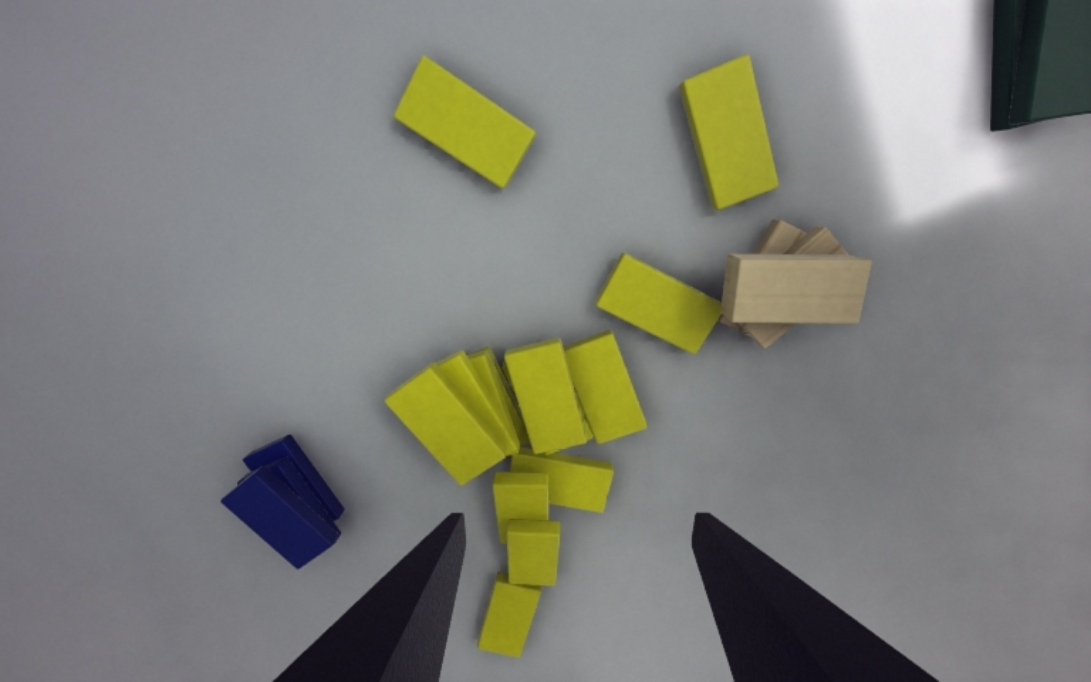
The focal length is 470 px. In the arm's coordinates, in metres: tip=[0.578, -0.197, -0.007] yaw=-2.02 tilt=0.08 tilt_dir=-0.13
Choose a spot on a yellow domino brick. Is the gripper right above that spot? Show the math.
Yellow domino brick: at (453, 100)
Where the gripper would land: (571, 394)
Gap right in the image ≈ -0.040 m
Gap up in the image ≈ 0.099 m
Image right, in the arm's axes = (cos(yaw), sin(yaw)) = (cos(-2.02), sin(-2.02)) = (-0.434, -0.901)
Image up, in the arm's axes = (-sin(yaw), cos(yaw)) = (0.901, -0.434)
Move = gap right · image right + gap up · image up = -0.040 · (-0.434, -0.901) + 0.099 · (0.901, -0.434) = (0.107, -0.007) m
Goal = tip + move = (0.578, -0.197) + (0.107, -0.007) = (0.685, -0.204) m
Length of the move = √(0.107² + (-0.007)²) = 0.107 m
Lined up (within 0.02 m)? 0.107 ≥ 0.02, so no
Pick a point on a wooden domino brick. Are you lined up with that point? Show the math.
Wooden domino brick: at (799, 284)
Where the gripper would land: (571, 394)
Gap right in the image ≈ 0.069 m
Gap up in the image ≈ 0.044 m
Image right, in the arm's axes = (cos(yaw), sin(yaw)) = (cos(-2.02), sin(-2.02)) = (-0.434, -0.901)
Image up, in the arm's axes = (-sin(yaw), cos(yaw)) = (0.901, -0.434)
Move = gap right · image right + gap up · image up = 0.069 · (-0.434, -0.901) + 0.044 · (0.901, -0.434) = (0.010, -0.081) m
Goal = tip + move = (0.578, -0.197) + (0.010, -0.081) = (0.588, -0.278) m
Length of the move = √(0.010² + (-0.081)²) = 0.082 m
Lined up (within 0.02 m)? 0.082 ≥ 0.02, so no
